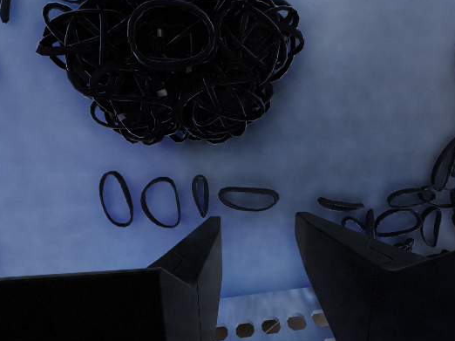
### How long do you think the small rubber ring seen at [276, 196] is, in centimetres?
It comes to about 2.5 cm.

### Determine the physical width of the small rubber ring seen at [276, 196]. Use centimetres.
Something like 1.0 cm.

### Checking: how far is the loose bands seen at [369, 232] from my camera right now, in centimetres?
The camera is 13.0 cm from the loose bands seen at [369, 232].

